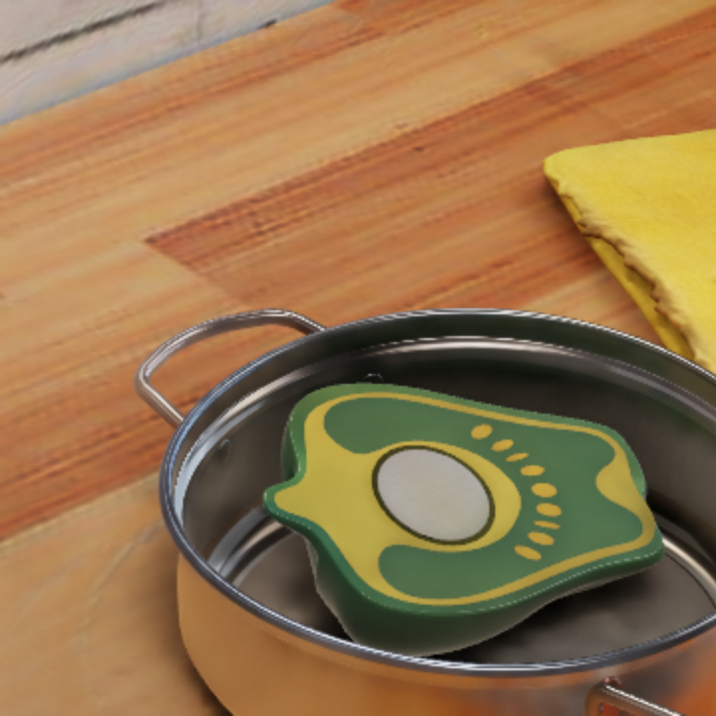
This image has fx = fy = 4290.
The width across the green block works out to 0.063m.
